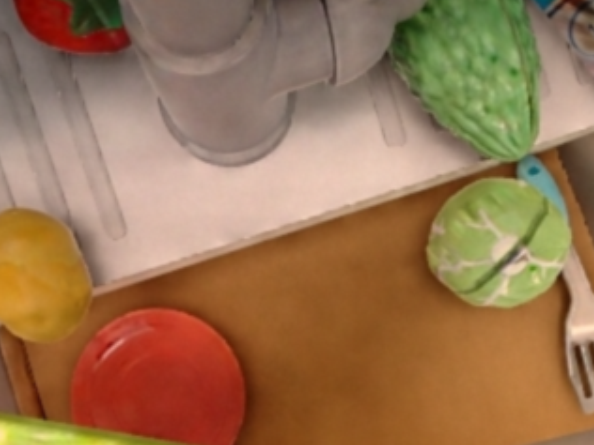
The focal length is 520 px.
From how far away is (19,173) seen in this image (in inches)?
7.56

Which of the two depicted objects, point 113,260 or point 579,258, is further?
point 579,258

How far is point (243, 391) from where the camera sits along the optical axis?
0.263 meters

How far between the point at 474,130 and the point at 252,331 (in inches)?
6.37

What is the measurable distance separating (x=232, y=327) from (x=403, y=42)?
174 mm

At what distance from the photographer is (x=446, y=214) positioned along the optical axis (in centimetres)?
24.0

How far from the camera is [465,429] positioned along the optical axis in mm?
271

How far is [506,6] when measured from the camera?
0.528 ft

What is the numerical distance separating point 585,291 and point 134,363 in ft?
0.772

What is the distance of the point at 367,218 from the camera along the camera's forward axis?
0.935ft

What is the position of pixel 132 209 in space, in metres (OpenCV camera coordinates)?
(-0.061, -0.004, 0.192)

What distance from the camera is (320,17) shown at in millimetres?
139

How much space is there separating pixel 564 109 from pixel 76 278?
7.19 inches

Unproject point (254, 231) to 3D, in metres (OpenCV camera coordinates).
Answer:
(-0.016, 0.004, 0.192)

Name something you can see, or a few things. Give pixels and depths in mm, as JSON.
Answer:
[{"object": "yellow potato", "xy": [15, 250], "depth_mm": 158}, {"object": "green cabbage", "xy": [527, 250], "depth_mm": 218}, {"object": "tap lever", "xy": [358, 32], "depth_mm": 141}]

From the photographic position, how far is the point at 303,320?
10.95 inches

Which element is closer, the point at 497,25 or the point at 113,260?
the point at 497,25

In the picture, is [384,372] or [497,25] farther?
[384,372]
